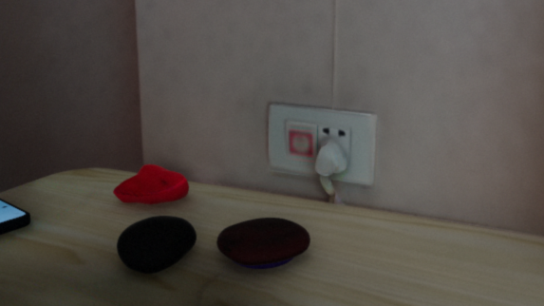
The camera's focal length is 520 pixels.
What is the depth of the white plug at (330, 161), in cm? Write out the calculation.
Actual size: about 3.2 cm
Endpoints: (325, 142), (333, 173)
Size in the image = sqrt((333 - 325)^2 + (173 - 142)^2) = 32 px
Depth = focal length * actual size / size in the image = 520 * 3.2 / 32 = 52.0 cm
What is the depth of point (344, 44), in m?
0.53
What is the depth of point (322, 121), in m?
0.54
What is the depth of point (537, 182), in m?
0.48
